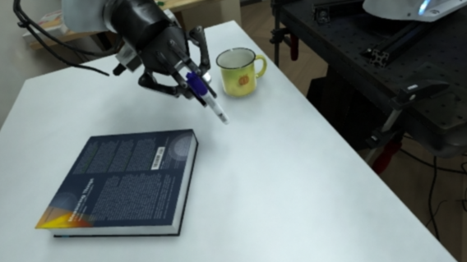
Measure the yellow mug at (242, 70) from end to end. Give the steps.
True size: about 12.5 cm
Edges: (221, 77), (267, 64)
Apparent size = sqrt((267 - 221)^2 + (77 - 64)^2) = 48 px
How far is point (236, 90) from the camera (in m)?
0.552
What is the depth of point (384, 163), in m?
0.482
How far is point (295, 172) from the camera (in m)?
0.415
